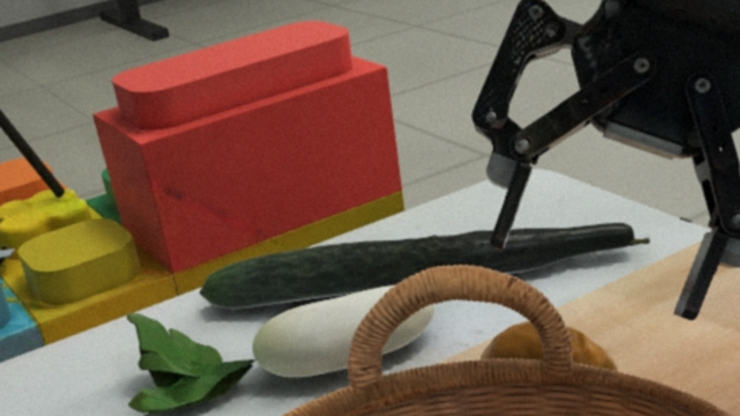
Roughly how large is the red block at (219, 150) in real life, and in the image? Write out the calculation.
Physical span ≈ 33.4 cm
Opposite edges: (110, 182), (391, 102)
Apparent span = √((391 - 110)² + (182 - 102)²) = 292 px
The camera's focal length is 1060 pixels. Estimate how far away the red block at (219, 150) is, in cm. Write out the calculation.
Distance = focal length × physical span / apparent span = 1060 × 33.4 / 292 = 121.2 cm
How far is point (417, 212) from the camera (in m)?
0.950
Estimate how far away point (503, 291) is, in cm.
53.3
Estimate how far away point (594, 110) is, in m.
0.442
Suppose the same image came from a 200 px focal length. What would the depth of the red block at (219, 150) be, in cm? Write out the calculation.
Distance = focal length × physical span / apparent span = 200 × 33.4 / 292 = 22.9 cm
